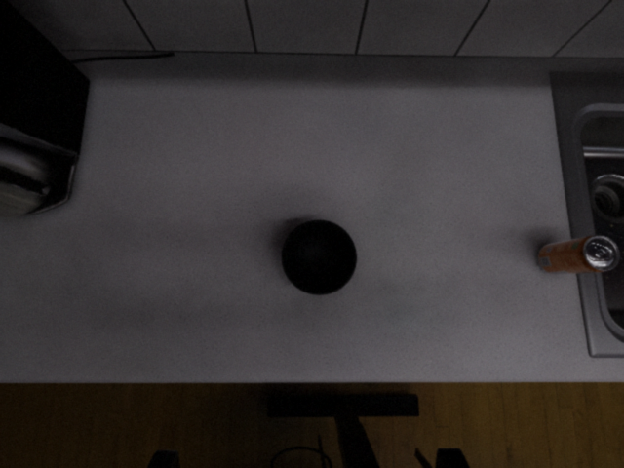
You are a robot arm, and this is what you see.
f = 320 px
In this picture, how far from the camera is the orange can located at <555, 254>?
54.6 centimeters.
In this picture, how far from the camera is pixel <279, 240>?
59.0 centimeters.
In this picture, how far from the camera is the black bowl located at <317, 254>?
57.9 centimeters.
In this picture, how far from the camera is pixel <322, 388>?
135.8 centimeters.
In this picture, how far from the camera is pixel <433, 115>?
64.0 centimeters.
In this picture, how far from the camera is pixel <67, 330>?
55.6 centimeters.
